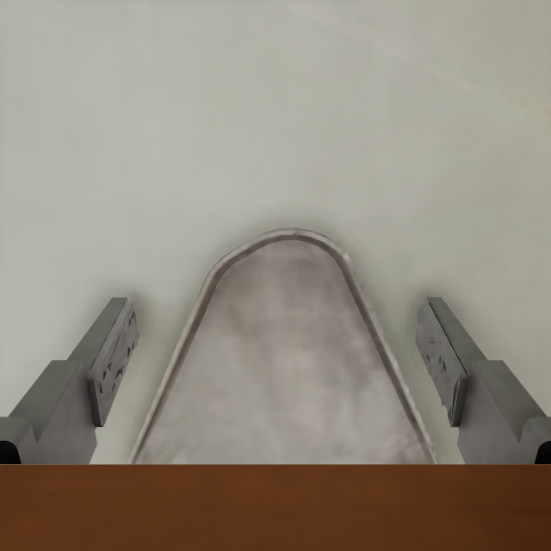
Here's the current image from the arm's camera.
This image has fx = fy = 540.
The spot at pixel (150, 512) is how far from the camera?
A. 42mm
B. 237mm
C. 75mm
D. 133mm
C. 75mm
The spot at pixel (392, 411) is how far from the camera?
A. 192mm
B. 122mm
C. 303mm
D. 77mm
A. 192mm
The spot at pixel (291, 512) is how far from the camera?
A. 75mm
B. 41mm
A. 75mm
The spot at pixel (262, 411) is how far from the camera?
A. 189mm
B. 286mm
A. 189mm
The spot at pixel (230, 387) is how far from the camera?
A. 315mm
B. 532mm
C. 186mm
C. 186mm
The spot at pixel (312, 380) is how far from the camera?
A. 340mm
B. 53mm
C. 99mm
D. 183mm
D. 183mm
